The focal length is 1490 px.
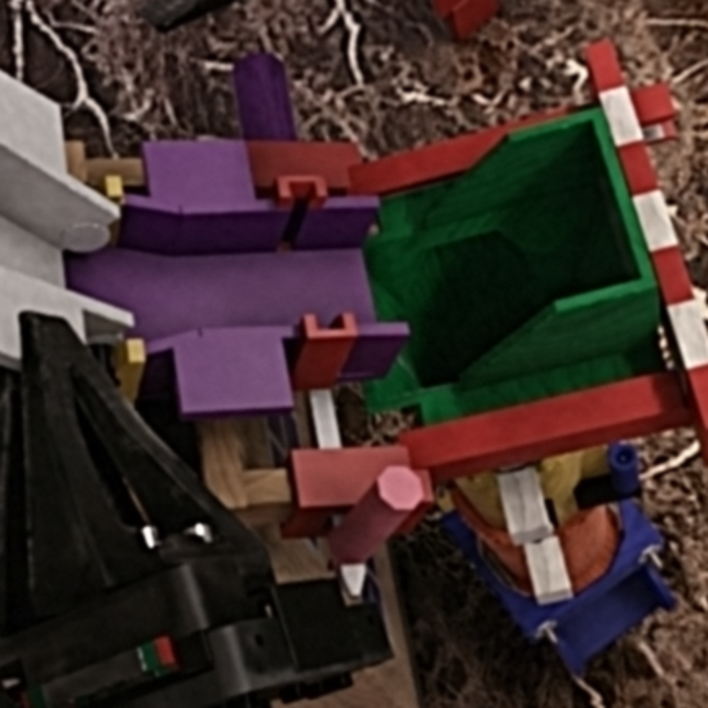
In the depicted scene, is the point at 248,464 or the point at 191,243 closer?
the point at 191,243

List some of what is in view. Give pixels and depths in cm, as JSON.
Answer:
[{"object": "bracket", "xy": [315, 488], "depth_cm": 40.7}, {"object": "pink peg", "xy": [372, 519], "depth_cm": 38.5}, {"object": "blue chute", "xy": [619, 596], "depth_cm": 67.6}]

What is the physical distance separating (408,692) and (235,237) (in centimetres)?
31.4

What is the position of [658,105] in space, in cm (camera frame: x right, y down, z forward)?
(9.0, -7.4, 45.1)

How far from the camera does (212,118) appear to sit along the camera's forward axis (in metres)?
0.889

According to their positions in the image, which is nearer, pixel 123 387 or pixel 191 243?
pixel 123 387

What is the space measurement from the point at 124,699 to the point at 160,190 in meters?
0.162

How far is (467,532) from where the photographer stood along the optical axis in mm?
649

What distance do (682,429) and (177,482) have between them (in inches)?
17.50

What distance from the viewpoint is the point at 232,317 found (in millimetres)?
421

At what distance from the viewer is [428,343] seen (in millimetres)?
497

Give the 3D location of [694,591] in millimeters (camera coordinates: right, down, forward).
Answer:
(159, 111, 709)

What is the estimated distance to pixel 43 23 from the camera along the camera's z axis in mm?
951

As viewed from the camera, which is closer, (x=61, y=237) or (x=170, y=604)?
(x=170, y=604)

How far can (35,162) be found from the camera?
14.84 inches

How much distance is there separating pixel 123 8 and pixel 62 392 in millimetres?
652

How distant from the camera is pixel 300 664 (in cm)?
29.8

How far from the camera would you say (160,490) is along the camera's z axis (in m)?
0.350
